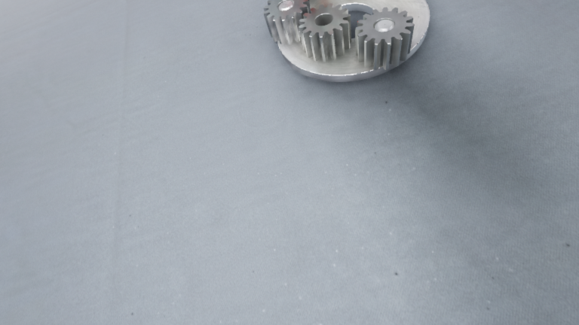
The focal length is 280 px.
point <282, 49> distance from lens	10.5 inches
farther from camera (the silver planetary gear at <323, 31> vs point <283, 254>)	the silver planetary gear at <323, 31>
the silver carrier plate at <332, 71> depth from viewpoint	9.4 inches
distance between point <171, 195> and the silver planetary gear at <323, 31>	6.9 inches
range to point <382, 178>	7.5 inches
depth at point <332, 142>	8.4 inches
